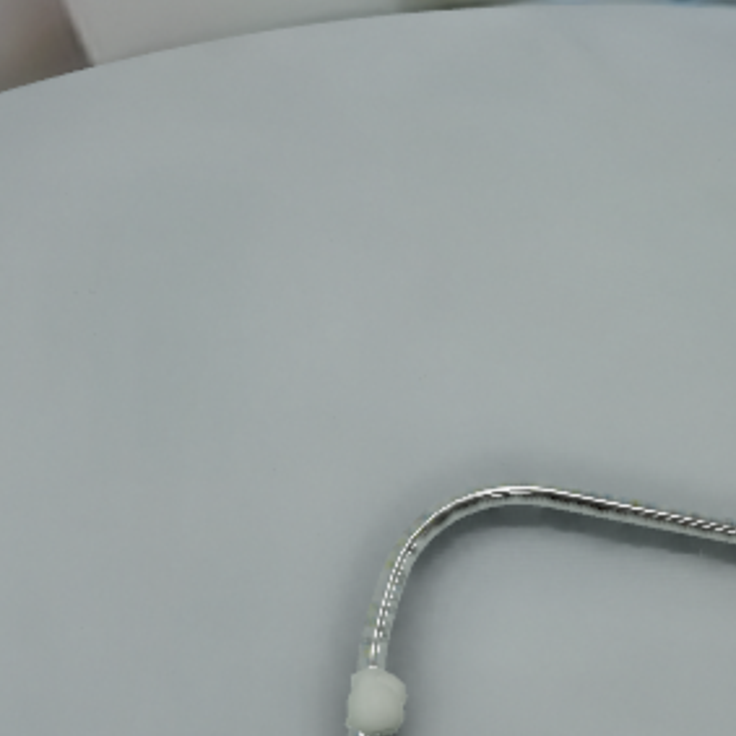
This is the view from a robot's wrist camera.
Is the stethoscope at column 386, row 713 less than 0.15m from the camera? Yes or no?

Yes.

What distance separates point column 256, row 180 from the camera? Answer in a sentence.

Its depth is about 0.219m.

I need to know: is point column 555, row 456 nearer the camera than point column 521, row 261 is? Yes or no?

Yes.

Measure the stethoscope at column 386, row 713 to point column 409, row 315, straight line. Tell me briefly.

Looks like 0.095m.

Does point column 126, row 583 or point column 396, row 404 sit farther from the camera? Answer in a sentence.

Point column 396, row 404 sits farther back.

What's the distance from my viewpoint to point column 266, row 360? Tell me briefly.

Approximately 0.173m.

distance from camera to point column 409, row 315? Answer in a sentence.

The depth is 0.180m.

